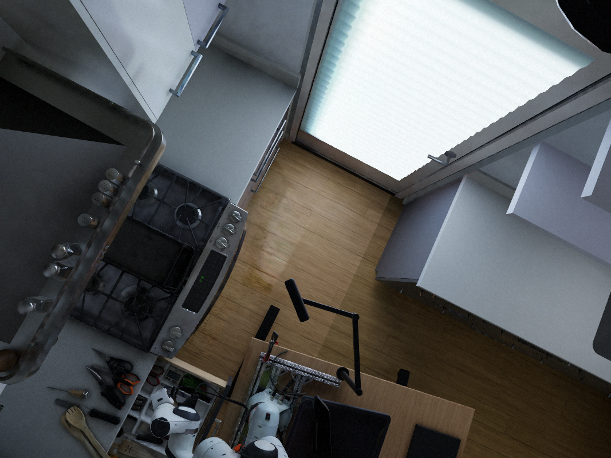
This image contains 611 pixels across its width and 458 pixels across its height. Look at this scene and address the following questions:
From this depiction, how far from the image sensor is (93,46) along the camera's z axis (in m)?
0.922

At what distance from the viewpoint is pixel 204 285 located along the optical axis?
1.844m

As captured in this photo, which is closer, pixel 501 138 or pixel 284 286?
pixel 501 138

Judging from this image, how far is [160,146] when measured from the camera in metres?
1.088

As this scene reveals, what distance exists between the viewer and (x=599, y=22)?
343 mm

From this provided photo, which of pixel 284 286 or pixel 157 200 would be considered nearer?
pixel 157 200

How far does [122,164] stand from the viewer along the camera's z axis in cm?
106.8

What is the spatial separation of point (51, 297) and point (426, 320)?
247.6 cm

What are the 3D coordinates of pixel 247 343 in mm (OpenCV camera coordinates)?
(-397, 785, 2716)

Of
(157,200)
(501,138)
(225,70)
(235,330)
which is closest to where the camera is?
(501,138)

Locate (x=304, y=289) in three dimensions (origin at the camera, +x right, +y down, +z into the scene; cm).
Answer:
(-0.6, 43.0, 280.6)

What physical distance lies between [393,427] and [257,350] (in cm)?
78.5

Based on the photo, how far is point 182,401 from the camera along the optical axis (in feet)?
6.273

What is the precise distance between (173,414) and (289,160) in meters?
1.882

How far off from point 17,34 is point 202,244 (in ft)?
3.343

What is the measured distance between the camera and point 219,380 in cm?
193.1

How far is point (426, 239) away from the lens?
7.298 ft

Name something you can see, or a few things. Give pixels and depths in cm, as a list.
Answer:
- glass shaker (64,269): 96.5 cm
- black griddle (174,265): 178.4 cm
